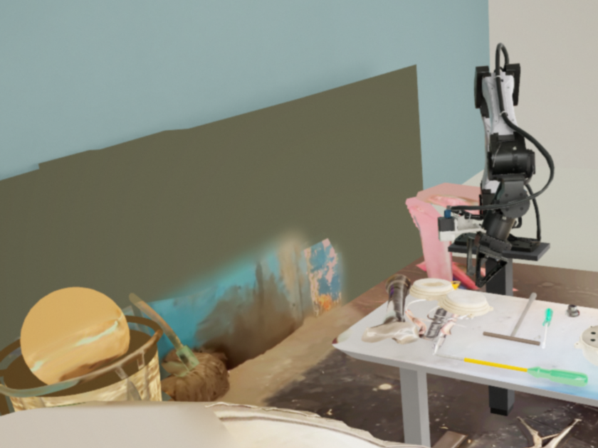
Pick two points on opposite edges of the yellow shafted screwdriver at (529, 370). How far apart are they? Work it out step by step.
Real size ≈ 27.5 cm
Edges: (435, 355), (588, 380)
Size in pixels = √((588 − 435)² + (380 − 355)²) = 155 px
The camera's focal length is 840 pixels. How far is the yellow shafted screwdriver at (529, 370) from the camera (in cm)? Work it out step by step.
Depth = focal length × real size / size in pixels = 840 × 27.5 / 155 = 149.0 cm
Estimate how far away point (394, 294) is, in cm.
172.6
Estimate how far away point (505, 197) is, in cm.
155.0
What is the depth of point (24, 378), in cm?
180.0
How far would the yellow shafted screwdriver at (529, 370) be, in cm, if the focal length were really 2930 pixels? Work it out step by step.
Depth = focal length × real size / size in pixels = 2930 × 27.5 / 155 = 519.8 cm
